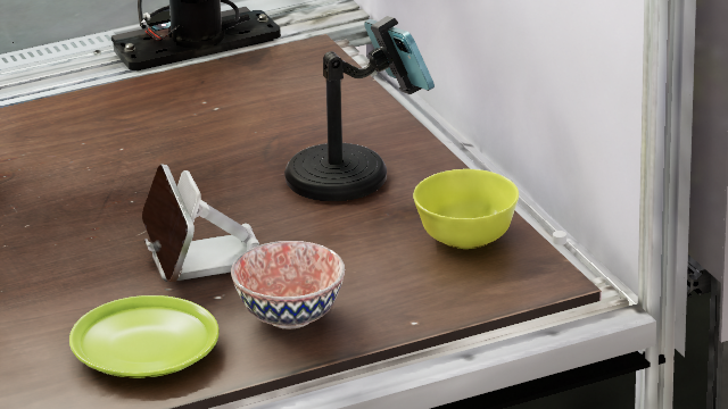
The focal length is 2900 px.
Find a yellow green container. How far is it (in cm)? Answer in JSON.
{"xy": [481, 222], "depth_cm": 306.4}
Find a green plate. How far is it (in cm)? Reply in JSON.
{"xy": [146, 339], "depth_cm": 295.7}
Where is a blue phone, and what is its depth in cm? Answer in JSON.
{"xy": [416, 63], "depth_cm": 316.2}
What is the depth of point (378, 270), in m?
3.075
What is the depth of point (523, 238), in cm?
312.7
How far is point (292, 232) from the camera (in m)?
3.154
